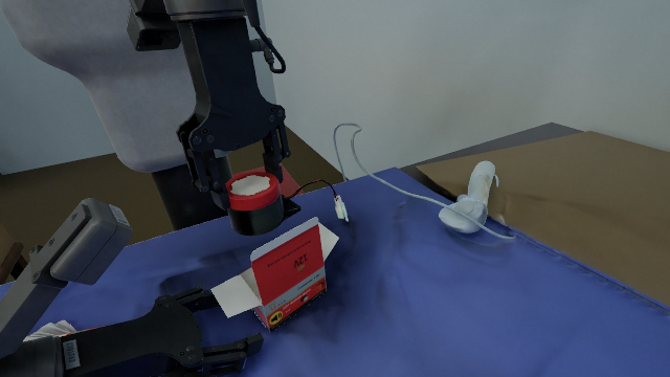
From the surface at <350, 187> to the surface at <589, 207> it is 14.9 inches.
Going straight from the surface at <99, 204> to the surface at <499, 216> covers 18.9 inches.
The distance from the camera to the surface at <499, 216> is 18.3 inches.
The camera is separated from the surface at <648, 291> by 13.5 inches.
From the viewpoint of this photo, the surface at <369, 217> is 19.7 inches away.
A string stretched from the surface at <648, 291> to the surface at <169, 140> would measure 24.6 inches.
